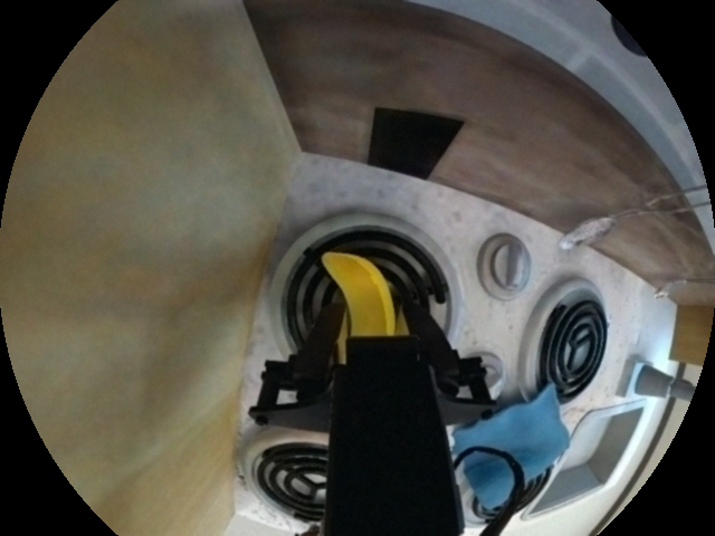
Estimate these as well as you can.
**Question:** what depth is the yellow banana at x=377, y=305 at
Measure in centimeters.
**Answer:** About 12.6 centimeters

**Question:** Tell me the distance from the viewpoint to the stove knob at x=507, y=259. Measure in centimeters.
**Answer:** About 16.2 centimeters

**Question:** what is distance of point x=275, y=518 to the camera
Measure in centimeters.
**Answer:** About 15.6 centimeters

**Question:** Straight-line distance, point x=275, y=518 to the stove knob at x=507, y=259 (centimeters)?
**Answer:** About 33.9 centimeters

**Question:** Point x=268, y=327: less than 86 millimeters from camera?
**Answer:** No

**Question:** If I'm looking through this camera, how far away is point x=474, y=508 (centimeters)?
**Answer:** About 14.0 centimeters

